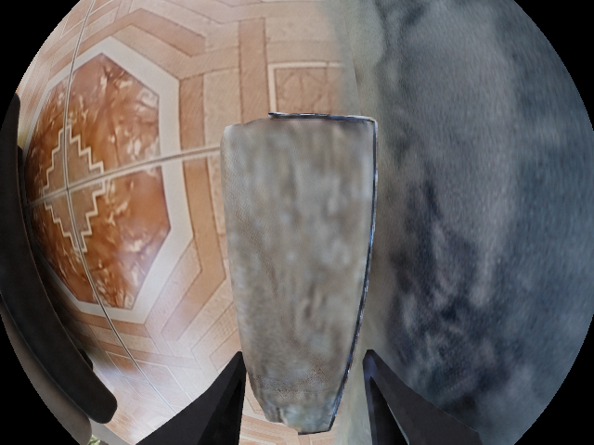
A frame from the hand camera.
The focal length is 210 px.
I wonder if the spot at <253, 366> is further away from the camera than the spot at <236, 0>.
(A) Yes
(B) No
(B) No
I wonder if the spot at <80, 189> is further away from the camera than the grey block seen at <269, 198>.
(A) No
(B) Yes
(B) Yes
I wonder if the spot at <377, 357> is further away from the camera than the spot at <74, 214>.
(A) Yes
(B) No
(B) No
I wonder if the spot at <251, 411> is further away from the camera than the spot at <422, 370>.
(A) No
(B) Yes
(B) Yes
